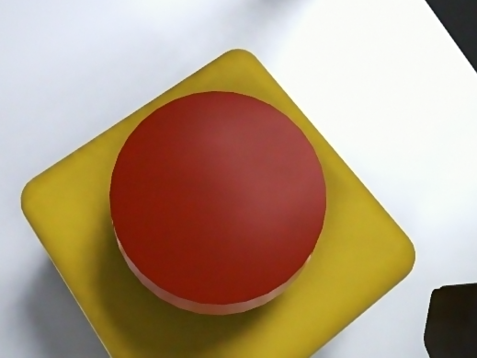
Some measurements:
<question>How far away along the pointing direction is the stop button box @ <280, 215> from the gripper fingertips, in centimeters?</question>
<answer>1.2</answer>
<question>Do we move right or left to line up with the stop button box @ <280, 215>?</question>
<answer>right</answer>
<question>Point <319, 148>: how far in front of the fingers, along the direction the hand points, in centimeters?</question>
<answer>4.9</answer>
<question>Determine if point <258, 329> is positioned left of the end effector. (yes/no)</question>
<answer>no</answer>
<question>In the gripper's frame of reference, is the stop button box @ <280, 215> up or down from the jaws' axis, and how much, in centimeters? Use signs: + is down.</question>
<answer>-1.1</answer>
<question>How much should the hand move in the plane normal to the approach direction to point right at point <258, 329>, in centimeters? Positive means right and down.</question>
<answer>[1.1, 2.2]</answer>
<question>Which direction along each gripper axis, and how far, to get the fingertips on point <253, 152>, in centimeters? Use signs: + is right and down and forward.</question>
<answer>[0.8, -2.0, 2.0]</answer>
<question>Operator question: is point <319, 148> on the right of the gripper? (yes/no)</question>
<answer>yes</answer>
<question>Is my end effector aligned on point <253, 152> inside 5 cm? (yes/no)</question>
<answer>yes</answer>
